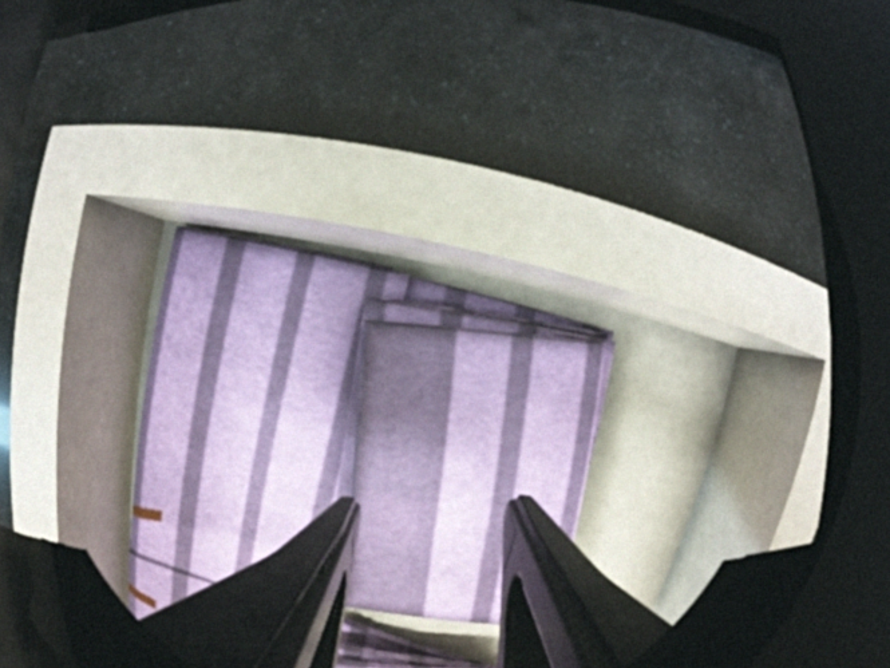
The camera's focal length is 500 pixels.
What movement along the gripper's own three axes takes its tips to pixel column 493, row 27, in millimetres? -> 21 mm to the right, 132 mm up, 132 mm forward
I need the offset from my fingertips to pixel column 64, row 398 along my own left/right, up/down and forward/back axes. Measure in millimetres. -> 114 mm to the left, 9 mm up, 29 mm forward
need to line up on pixel column 756, row 261, how much each way
Measure in millimetres. -> 96 mm to the right, 56 mm up
how much further forward from the jaw tips to pixel column 756, row 261
Measure in millimetres. -> 49 mm
